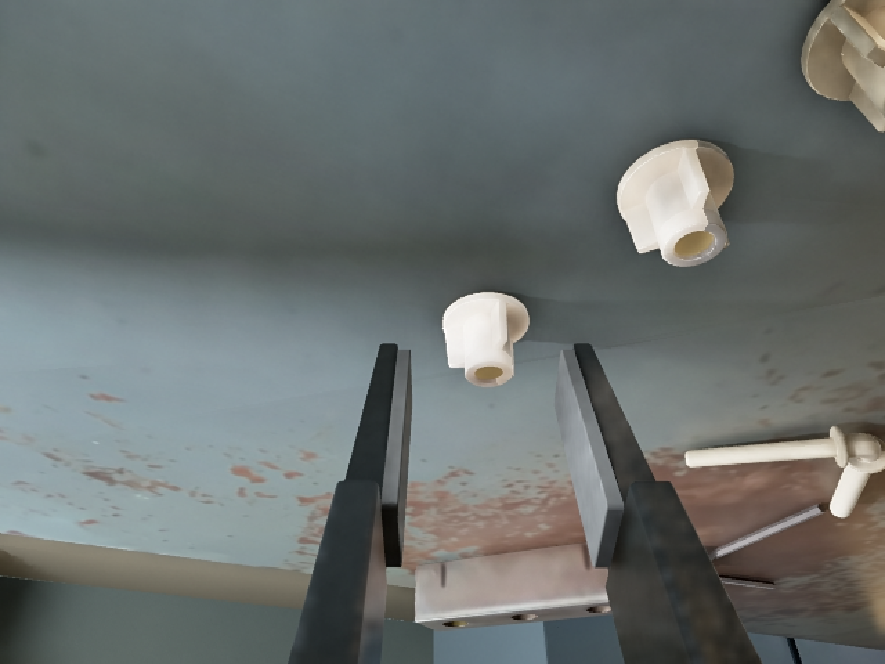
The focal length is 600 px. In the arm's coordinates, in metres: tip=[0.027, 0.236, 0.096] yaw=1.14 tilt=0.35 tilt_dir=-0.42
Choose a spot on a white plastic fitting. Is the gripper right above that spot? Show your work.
White plastic fitting: pixel (479, 336)
Going straight down, the gripper lands at: (480, 310)
Error right in the picture ≈ 0.000 m
Error up in the picture ≈ -0.001 m
Picture right, in the arm's axes = (cos(yaw), sin(yaw)) = (cos(1.14), sin(1.14)) = (0.418, 0.909)
Picture up, in the arm's axes = (-sin(yaw), cos(yaw)) = (-0.909, 0.418)
Move = error right · picture right + error up · picture up = 0.000 · (0.418, 0.909) + (-0.001) · (-0.909, 0.418) = (0.001, 0.000) m
Goal = tip + move = (0.027, 0.236) + (0.001, 0.000) = (0.028, 0.236) m
Distance to move = √(0.001² + 0.000²) = 0.001 m
Lined up (within 0.02 m)? 0.001 < 0.02, so yes
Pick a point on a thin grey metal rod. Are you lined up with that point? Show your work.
Thin grey metal rod: pixel (812, 511)
Going straight down, the gripper lands at: (480, 310)
Error right in the picture ≈ 0.161 m
Error up in the picture ≈ -0.147 m
Picture right, in the arm's axes = (cos(yaw), sin(yaw)) = (cos(1.14), sin(1.14)) = (0.418, 0.909)
Picture up, in the arm's axes = (-sin(yaw), cos(yaw)) = (-0.909, 0.418)
Move = error right · picture right + error up · picture up = 0.161 · (0.418, 0.909) + (-0.147) · (-0.909, 0.418) = (0.201, 0.085) m
Goal = tip + move = (0.027, 0.236) + (0.201, 0.085) = (0.228, 0.321) m
Distance to move = √(0.201² + 0.085²) = 0.218 m
Lined up (within 0.02 m)? 0.218 ≥ 0.02, so no
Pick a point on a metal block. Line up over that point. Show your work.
Metal block: pixel (538, 591)
Going straight down, the gripper lands at: (480, 310)
Error right in the picture ≈ 0.040 m
Error up in the picture ≈ -0.209 m
Picture right, in the arm's axes = (cos(yaw), sin(yaw)) = (cos(1.14), sin(1.14)) = (0.418, 0.909)
Picture up, in the arm's axes = (-sin(yaw), cos(yaw)) = (-0.909, 0.418)
Move = error right · picture right + error up · picture up = 0.040 · (0.418, 0.909) + (-0.209) · (-0.909, 0.418) = (0.207, -0.051) m
Goal = tip + move = (0.027, 0.236) + (0.207, -0.051) = (0.234, 0.185) m
Distance to move = √(0.207² + (-0.051)²) = 0.213 m
Already lined up (within 0.02 m)? 0.213 ≥ 0.02, so no
